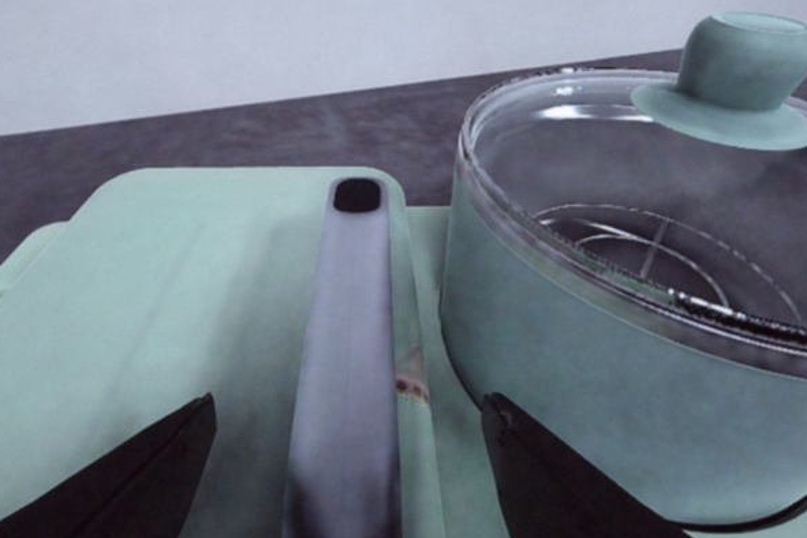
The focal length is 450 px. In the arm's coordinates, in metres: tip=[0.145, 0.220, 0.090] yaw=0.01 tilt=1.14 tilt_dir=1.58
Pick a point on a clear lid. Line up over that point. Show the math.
Clear lid: pixel (799, 194)
Going straight down, the gripper lands at: (351, 433)
Gap right in the picture ~ 0.108 m
Gap up in the picture ~ 0.037 m
Picture right, in the arm's axes = (cos(yaw), sin(yaw)) = (cos(0.01), sin(0.01)) = (1.000, 0.010)
Picture up, in the arm's axes = (-sin(yaw), cos(yaw)) = (-0.010, 1.000)
Move = gap right * picture right + gap up * picture up = 0.108 * (1.000, 0.010) + 0.037 * (-0.010, 1.000) = (0.108, 0.038) m
Target = tip + move = (0.145, 0.220) + (0.108, 0.038) = (0.253, 0.258) m
Distance to move = sqrt(0.108**2 + 0.038**2) = 0.114 m
Lined up before the move (within 0.02 m)? 0.114 >= 0.02, so no
